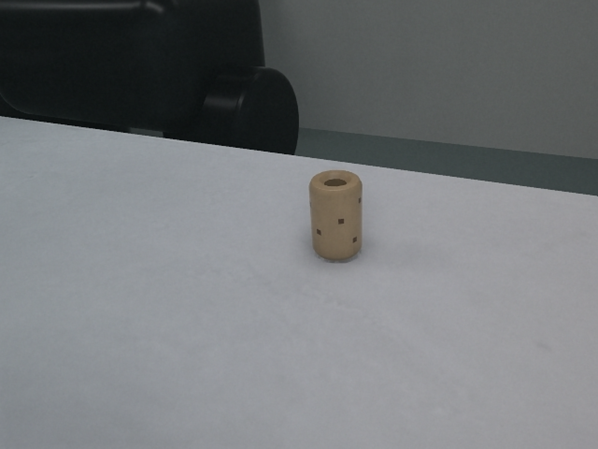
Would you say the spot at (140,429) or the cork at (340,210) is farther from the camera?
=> the cork at (340,210)
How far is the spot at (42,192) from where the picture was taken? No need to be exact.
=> 0.23m
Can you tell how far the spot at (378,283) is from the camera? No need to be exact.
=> 0.15m
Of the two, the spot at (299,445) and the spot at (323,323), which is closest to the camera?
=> the spot at (299,445)
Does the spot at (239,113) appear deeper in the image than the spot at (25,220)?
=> yep
